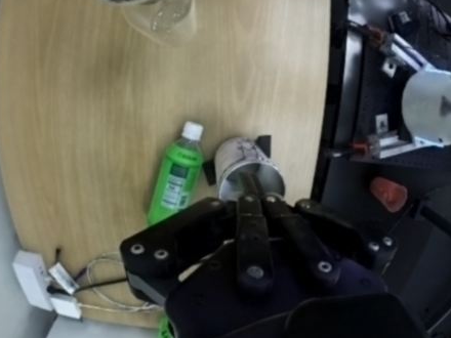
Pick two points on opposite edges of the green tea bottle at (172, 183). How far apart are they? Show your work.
Real size ~ 6.1 cm
Edges: (158, 179), (192, 189)
Size in pixels = sqrt((192 - 158)**2 + (189 - 179)**2) = 35 px
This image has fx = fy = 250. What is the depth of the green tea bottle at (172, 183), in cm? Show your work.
Depth = focal length * real size / size in pixels = 250 * 6.1 / 35 = 43.6 cm
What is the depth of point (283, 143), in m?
0.455
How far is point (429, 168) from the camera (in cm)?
49.6
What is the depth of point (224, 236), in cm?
12.5
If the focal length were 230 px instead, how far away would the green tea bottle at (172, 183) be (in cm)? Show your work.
Depth = focal length * real size / size in pixels = 230 * 6.1 / 35 = 40.1 cm
